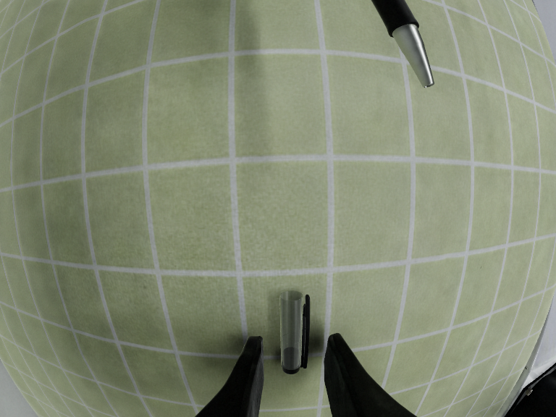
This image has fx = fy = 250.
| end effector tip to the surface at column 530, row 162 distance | 18 cm |
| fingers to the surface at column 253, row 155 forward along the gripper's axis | 2 cm |
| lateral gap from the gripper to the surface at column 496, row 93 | 12 cm right |
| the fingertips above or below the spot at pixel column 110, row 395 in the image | above |
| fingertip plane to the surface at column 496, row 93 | 3 cm |
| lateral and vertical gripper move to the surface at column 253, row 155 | 2 cm left, 8 cm up |
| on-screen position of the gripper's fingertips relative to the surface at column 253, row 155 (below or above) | below |
